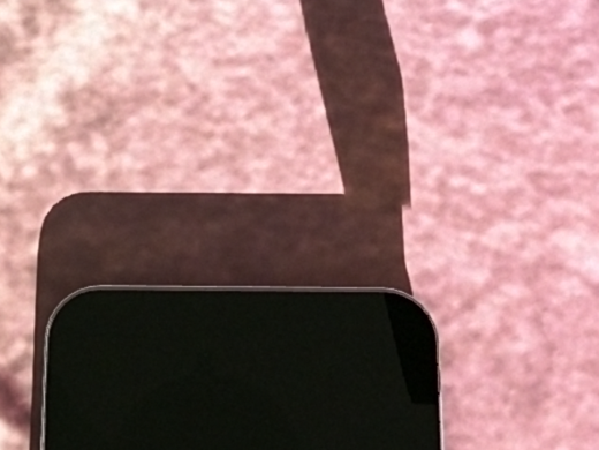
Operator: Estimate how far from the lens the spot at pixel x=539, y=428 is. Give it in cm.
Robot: Close to 12.8 cm.
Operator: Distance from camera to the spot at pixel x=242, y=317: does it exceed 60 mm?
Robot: yes
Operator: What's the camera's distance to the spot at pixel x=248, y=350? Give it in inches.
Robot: 4.5 in, roughly.
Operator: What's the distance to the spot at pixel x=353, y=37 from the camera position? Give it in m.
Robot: The depth is 0.143 m.
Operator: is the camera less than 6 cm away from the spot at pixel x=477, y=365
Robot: no
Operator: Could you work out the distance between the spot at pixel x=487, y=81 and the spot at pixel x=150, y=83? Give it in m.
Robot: Just about 0.068 m.
